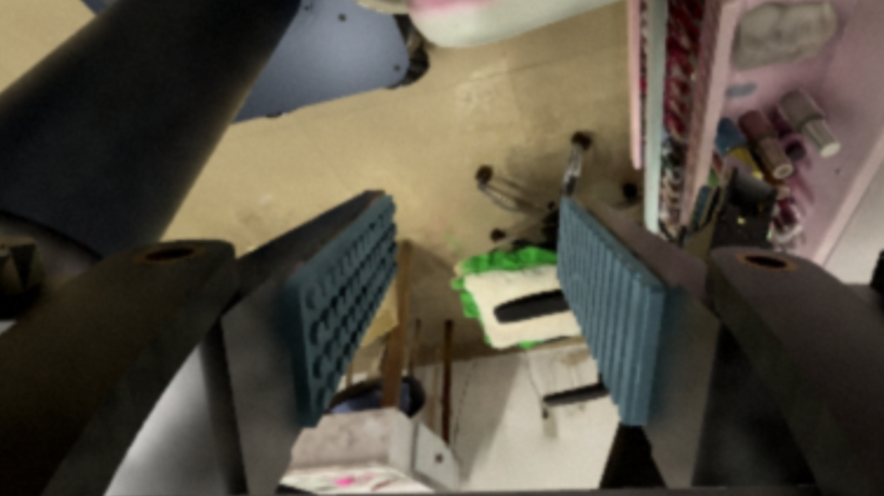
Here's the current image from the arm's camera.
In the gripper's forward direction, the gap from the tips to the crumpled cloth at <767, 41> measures 29.2 centimeters.
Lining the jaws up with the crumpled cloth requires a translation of 25.4 centimeters to the right and 9.1 centimeters up.
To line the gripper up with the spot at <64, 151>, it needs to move 32.3 centimeters to the left.
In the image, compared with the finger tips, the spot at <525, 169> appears higher.
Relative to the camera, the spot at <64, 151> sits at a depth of 33.9 centimeters.
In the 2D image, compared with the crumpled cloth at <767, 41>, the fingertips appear lower.
